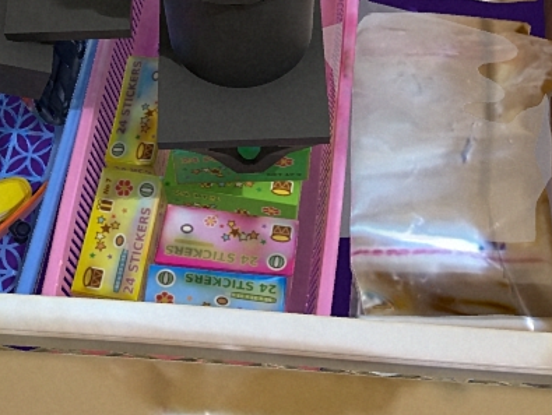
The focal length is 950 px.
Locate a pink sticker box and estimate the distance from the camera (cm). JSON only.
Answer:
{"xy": [187, 236], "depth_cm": 45.7}

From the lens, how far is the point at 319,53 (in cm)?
36.8

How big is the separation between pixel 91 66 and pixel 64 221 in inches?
3.49

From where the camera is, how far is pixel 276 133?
35.4cm

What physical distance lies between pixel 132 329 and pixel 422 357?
103 millimetres

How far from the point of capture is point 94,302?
0.34 meters

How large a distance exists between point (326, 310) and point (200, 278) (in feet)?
0.20

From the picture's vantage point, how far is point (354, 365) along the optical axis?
34.3cm

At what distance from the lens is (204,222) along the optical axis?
18.12 inches

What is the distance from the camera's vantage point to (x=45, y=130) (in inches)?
20.39

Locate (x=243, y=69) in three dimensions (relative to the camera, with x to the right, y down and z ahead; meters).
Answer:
(-0.012, -0.051, 0.350)

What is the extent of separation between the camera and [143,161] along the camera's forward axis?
18.62 inches

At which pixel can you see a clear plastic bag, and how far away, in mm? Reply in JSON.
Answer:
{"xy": [457, 246], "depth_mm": 454}

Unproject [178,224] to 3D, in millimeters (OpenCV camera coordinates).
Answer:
(-48, 8, 460)

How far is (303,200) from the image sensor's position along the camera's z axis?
50.1 centimetres
